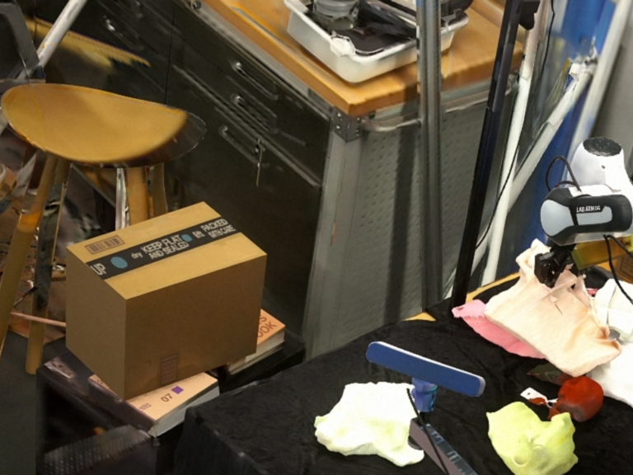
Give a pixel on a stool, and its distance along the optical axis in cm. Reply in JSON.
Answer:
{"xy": [108, 142], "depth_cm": 452.3}

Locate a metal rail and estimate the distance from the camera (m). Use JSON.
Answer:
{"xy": [430, 297], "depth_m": 4.685}

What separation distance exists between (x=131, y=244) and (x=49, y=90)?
629 millimetres

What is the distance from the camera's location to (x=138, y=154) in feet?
14.73

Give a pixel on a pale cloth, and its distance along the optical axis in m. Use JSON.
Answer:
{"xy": [526, 313], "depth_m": 3.805}

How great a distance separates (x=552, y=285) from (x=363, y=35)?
3.142 feet

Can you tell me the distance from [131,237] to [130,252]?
0.06 m

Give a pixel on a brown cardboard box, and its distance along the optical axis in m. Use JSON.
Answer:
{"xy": [199, 289], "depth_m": 4.103}

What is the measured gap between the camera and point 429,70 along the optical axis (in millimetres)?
4385

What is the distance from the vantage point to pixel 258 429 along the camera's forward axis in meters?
3.62

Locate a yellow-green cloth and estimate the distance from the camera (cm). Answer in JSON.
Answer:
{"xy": [520, 452], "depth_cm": 359.5}

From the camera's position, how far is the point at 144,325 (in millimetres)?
4061

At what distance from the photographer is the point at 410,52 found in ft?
14.85

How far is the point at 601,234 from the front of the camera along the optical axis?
354.8 cm

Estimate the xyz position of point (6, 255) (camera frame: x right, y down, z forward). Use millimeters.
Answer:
(-805, 46, 5365)

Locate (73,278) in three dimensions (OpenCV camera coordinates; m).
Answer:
(-0.485, 0.082, 4.132)

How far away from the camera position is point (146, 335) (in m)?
4.08

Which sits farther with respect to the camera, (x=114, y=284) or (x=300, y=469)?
(x=114, y=284)

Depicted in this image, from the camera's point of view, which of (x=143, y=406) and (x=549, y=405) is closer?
(x=549, y=405)

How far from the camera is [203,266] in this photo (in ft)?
13.50

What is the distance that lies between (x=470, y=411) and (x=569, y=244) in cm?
35.1

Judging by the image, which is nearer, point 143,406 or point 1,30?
point 143,406

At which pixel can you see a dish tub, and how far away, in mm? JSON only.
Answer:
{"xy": [363, 54], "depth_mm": 4363}
